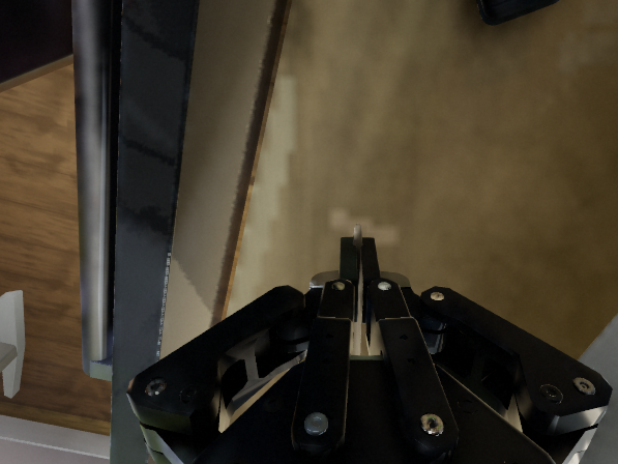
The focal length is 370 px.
Q1. What's the spatial distance between the surface at (113, 127) and the surface at (291, 410)? Answer in millimetres. Number only.
A1. 123

Q2. Judge whether the surface at (169, 392) lies more than 50 millimetres away from the camera. Write 1 for yes and 0 for no.
A2. 1

Q3. Give me the range from the camera to the surface at (482, 264). Answer in millimetres. Number only.
A3. 269

Q4. Is the surface at (113, 127) or the surface at (570, 453) the nearer one?
A4. surface at (570, 453)

Q5. Can you tell how far the surface at (291, 410) is from the camera? Answer in millimetres. Number only.
A5. 94

Q6. What distance is the surface at (583, 438) from the camera at? Answer in millimetres. Number only.
A6. 90

Q7. how far away is the surface at (207, 44) from the camera in this shot
Answer in millimetres. Number only.
A7. 112

Q8. Estimate how far the surface at (570, 453) lies from the surface at (482, 264) in the physical scene. Answer in millimetres. Number only.
A8. 198

